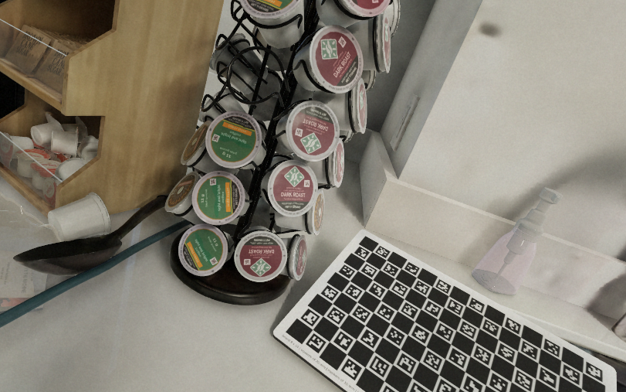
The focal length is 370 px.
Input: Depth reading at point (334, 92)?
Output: 29.1 centimetres
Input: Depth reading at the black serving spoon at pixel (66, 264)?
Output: 30.4 centimetres
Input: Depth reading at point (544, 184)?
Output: 64.5 centimetres
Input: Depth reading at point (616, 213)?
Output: 65.2 centimetres
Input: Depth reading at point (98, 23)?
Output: 48.0 centimetres
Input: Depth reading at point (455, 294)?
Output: 43.8 centimetres
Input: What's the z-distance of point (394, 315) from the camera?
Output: 40.0 centimetres
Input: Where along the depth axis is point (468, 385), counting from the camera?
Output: 35.5 centimetres
